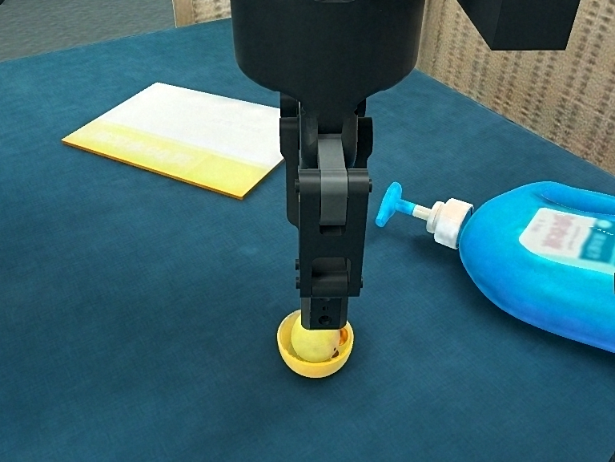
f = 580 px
Input: How much distance separates the camera from pixel column 160, row 290?
Output: 41.7 centimeters.
Input: Could you check if pixel column 444, row 11 is closer to the camera than 50 centimeters?
Output: No.
Input: which of pixel column 186, row 352 and pixel column 198, row 239 does the camera see from farther away
Output: Pixel column 198, row 239.
Input: Length of the straight line joining pixel column 444, row 11 and pixel column 425, row 70?
Output: 10.8 centimeters.
Input: I'm trying to tell which is farther from the camera, pixel column 98, row 233 or pixel column 425, row 70.
Output: Pixel column 425, row 70.
Input: For this image, determine the depth of pixel column 18, row 363.
Output: 36.6 centimeters.
Input: What's the distance between pixel column 18, row 363 and pixel column 160, row 290?
Output: 10.1 centimeters.
